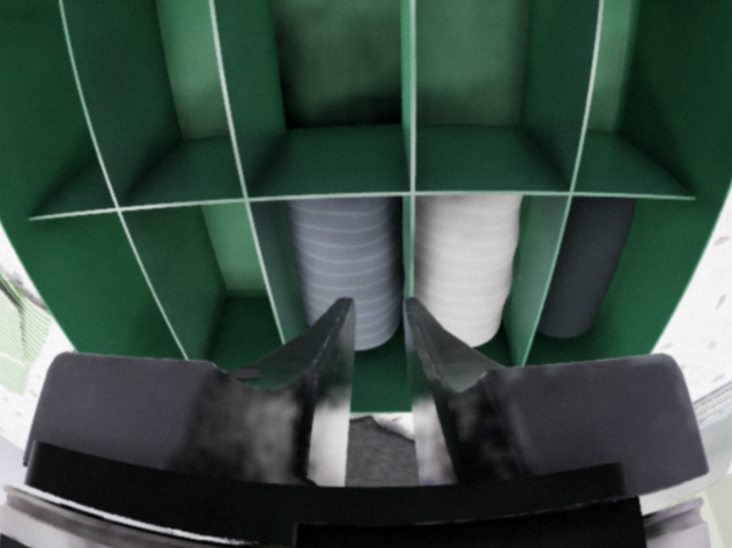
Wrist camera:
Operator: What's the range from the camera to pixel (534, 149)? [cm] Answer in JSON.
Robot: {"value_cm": 17.1}
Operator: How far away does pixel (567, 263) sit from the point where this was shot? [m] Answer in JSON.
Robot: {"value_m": 0.183}
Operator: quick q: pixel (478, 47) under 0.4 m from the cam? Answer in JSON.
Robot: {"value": true}
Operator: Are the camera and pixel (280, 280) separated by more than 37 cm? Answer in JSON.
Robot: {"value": false}
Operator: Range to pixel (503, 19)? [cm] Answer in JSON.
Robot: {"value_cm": 16.1}
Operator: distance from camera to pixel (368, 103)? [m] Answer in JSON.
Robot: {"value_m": 0.192}
